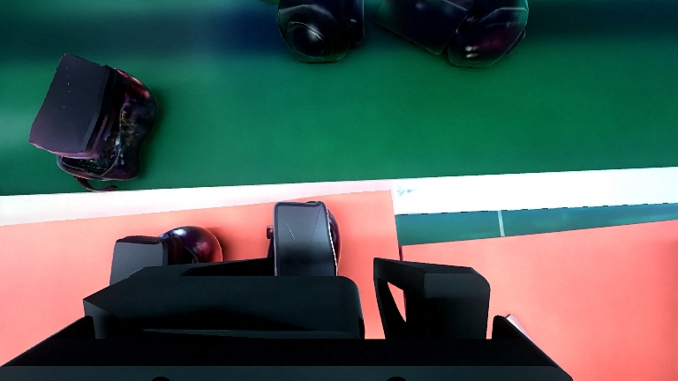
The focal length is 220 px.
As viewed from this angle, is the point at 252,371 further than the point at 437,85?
No

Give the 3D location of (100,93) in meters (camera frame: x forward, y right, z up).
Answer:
(0.195, -0.210, 0.086)

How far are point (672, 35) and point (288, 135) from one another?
471mm

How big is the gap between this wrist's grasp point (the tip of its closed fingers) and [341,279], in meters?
0.084

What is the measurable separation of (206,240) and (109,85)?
0.549 ft

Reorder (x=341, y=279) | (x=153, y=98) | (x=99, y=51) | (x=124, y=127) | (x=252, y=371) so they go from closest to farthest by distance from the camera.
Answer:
(x=252, y=371) → (x=341, y=279) → (x=124, y=127) → (x=153, y=98) → (x=99, y=51)

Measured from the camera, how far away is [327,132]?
0.817ft

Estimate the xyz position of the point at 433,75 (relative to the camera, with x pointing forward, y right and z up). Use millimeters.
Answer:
(259, 110, 134)

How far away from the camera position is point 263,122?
0.823 ft

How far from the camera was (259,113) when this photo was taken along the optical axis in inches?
9.93

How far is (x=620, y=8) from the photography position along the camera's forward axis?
271mm

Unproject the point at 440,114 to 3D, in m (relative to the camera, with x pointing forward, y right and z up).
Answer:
(0.252, 0.114, 0.086)

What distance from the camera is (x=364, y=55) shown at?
26.2 centimetres

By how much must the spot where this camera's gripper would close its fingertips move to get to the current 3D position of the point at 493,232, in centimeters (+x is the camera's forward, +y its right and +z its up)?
(7.7, 16.3, 0.8)

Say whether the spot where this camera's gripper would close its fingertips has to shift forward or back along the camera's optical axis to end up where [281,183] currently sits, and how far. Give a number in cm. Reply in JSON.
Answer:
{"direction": "forward", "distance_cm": 9.9}

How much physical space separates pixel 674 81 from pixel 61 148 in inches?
24.78

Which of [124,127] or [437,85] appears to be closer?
[124,127]

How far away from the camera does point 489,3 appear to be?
20.5 centimetres

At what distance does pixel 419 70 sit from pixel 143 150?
0.325 m

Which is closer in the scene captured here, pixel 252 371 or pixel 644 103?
pixel 252 371

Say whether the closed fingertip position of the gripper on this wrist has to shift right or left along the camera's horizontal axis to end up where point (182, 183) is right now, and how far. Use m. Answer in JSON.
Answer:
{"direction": "left", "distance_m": 0.159}

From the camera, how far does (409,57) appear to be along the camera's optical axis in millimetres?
262

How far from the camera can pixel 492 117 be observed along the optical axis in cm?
25.1

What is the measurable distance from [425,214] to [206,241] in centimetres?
20.1

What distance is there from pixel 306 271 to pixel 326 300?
106mm

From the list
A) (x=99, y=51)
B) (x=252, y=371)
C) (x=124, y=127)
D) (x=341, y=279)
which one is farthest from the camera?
(x=99, y=51)

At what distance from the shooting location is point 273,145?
24.7 cm
